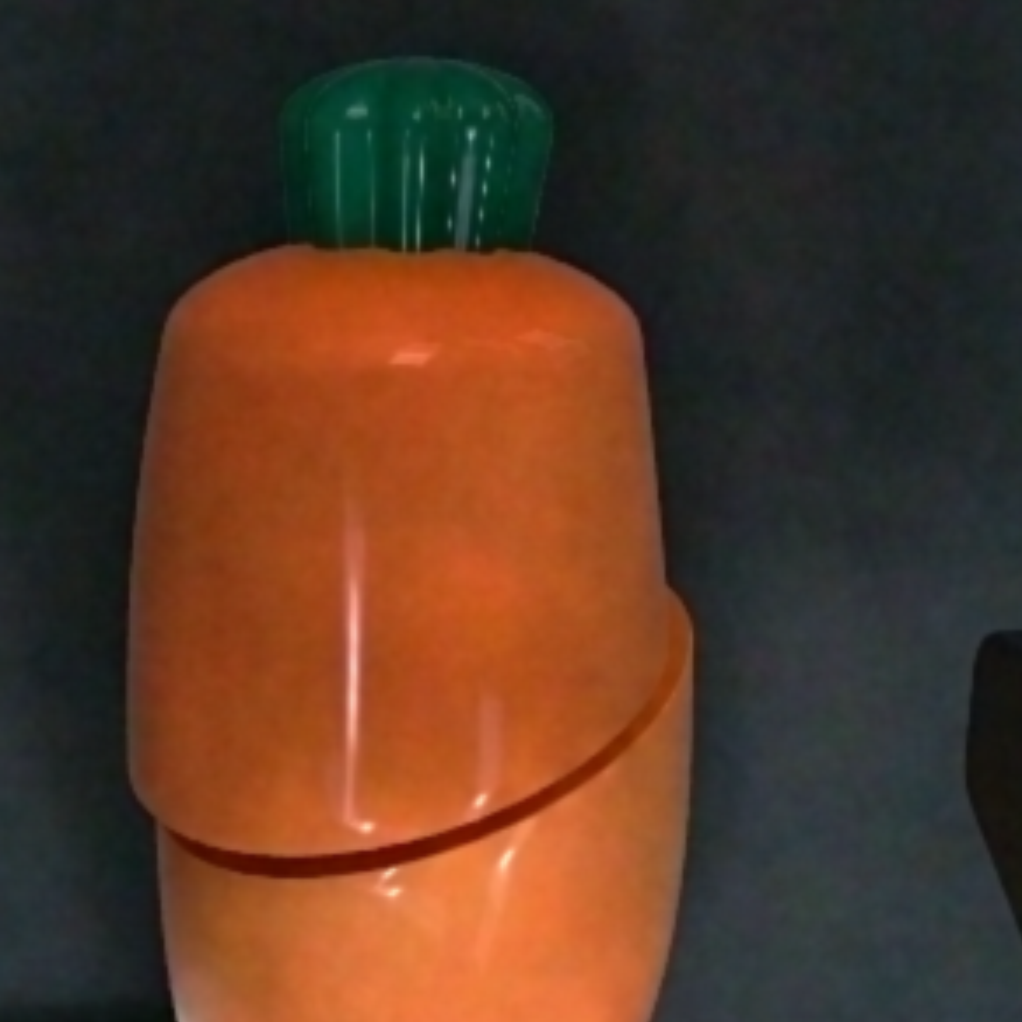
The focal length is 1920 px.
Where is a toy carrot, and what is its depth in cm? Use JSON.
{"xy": [456, 425], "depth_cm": 10.8}
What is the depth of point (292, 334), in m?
0.110
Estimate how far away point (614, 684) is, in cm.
11.3
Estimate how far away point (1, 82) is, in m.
0.137
